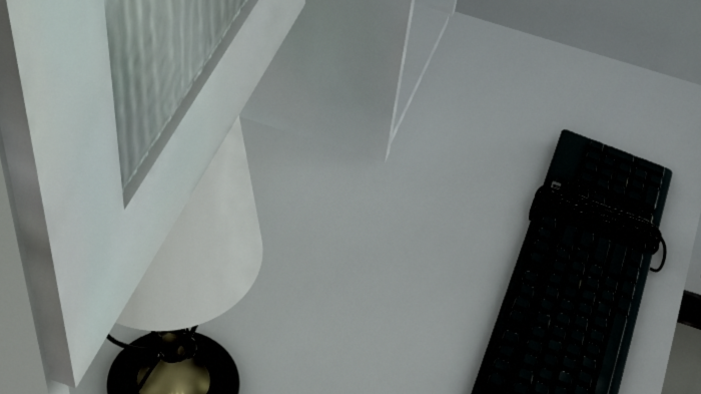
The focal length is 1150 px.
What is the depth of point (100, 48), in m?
0.427
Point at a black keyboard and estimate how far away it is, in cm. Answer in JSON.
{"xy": [590, 321], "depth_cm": 121.2}
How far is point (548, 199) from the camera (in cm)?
130.1
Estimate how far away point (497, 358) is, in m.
1.153
